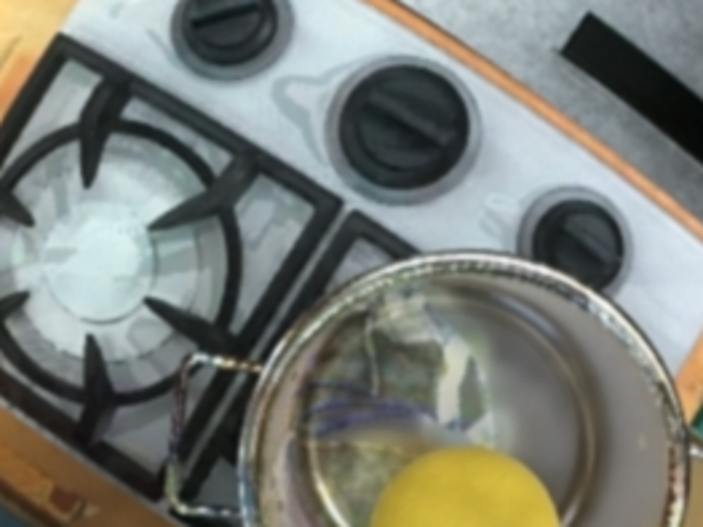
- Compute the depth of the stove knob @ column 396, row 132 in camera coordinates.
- Roughly 255 millimeters.
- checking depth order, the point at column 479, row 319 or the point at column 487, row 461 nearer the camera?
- The point at column 487, row 461.
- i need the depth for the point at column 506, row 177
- Roughly 268 millimeters.
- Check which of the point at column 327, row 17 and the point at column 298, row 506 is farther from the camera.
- The point at column 327, row 17.
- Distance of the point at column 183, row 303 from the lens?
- Roughly 265 millimeters.
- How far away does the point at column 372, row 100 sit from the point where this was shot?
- Roughly 247 millimeters.
